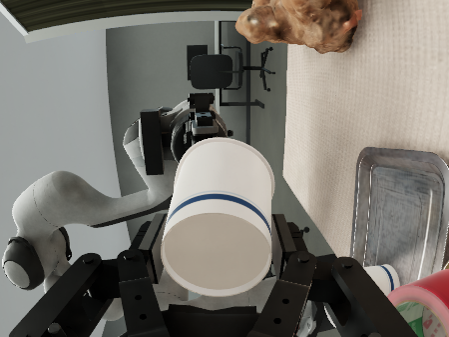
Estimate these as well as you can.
Straight-line distance, the white cup at 228,206 to the tray at 397,227: 11 inches.
The z-distance from the camera to the white cup at 228,206 is 5 inches.
The real-world width of the white cup at 228,206 is close to 2 inches.
